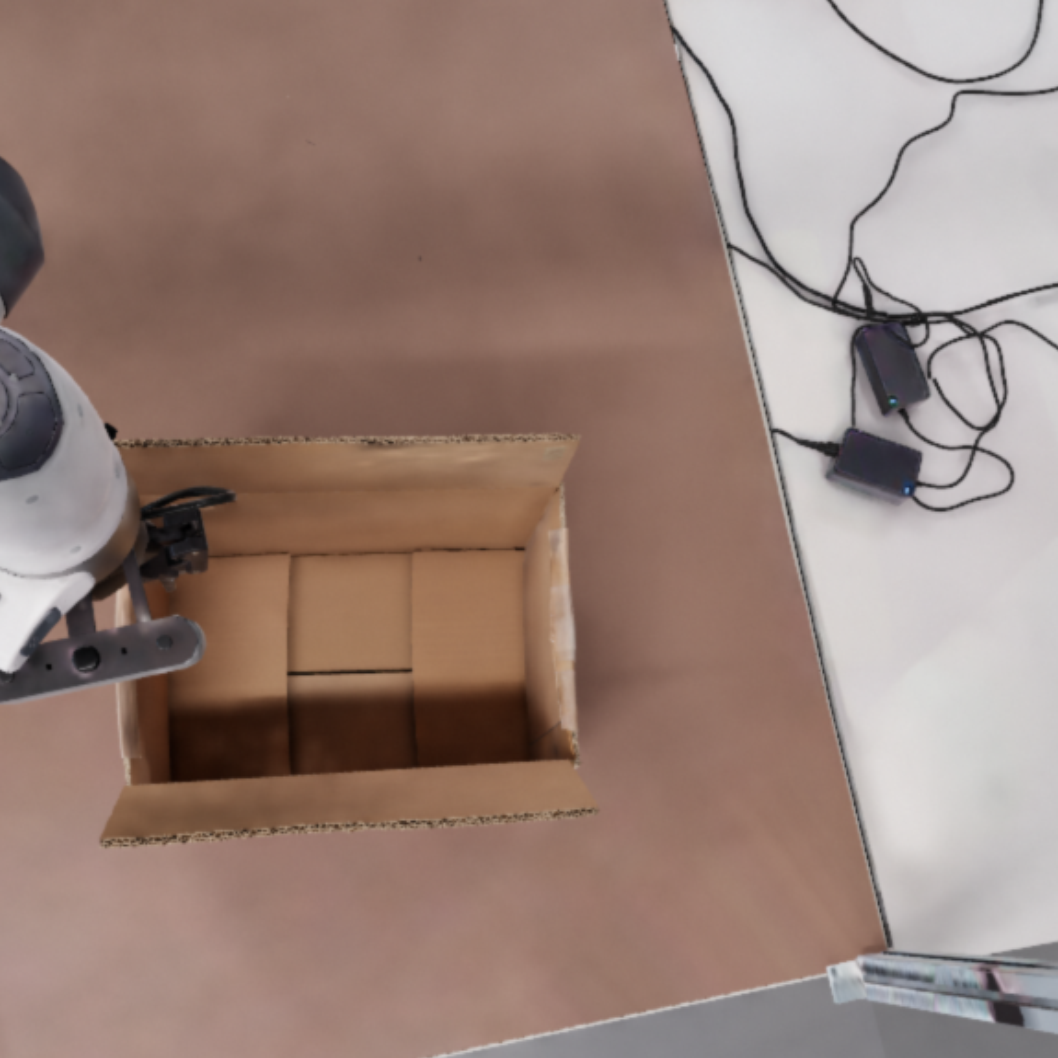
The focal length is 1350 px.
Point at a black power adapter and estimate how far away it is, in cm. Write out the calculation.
Pixel: (860, 449)
Endpoints: (837, 453), (917, 481)
Size in the image = √((917 − 837)² + (481 − 453)²) = 85 px
Physical size ≈ 8.3 cm
Distance from the camera = focal length × physical size ÷ size in the image = 1350 × 8.3 ÷ 85 = 131.8 cm
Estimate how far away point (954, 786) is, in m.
1.29
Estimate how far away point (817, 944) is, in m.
1.25
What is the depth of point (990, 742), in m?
1.30
